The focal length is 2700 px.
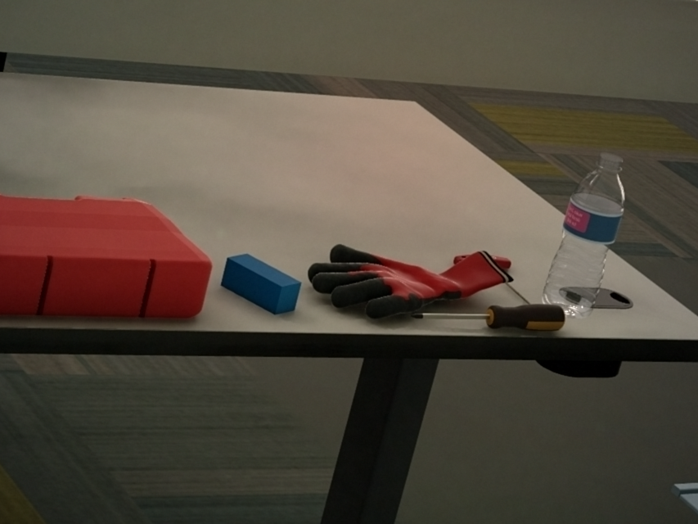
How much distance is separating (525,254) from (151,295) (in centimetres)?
67.5

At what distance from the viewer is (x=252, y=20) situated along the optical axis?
9.062 ft

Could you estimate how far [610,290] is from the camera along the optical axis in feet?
10.957

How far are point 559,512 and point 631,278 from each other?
120.3cm

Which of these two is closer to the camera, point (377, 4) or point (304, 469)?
point (377, 4)

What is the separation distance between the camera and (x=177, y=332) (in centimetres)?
288.6

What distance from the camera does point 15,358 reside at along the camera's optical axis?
15.062 feet

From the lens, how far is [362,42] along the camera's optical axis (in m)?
2.838

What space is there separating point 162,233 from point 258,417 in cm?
168.4

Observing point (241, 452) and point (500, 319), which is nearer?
point (500, 319)

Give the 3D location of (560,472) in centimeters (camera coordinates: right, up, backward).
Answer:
(36.9, -36.7, -469.6)

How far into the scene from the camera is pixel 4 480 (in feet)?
13.615

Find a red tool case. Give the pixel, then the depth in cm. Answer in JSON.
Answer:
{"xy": [0, 264], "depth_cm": 277.3}

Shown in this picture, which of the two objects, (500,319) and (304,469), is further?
(304,469)

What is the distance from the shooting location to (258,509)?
426.9cm

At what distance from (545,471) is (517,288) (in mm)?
1463

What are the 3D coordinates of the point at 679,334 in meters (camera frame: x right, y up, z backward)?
(0.398, -0.087, -3.255)

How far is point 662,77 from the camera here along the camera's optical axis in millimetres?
3052

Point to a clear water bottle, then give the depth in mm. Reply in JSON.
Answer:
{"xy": [570, 280], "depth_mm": 3189}

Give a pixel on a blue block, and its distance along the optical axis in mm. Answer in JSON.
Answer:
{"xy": [262, 284], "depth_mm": 3000}
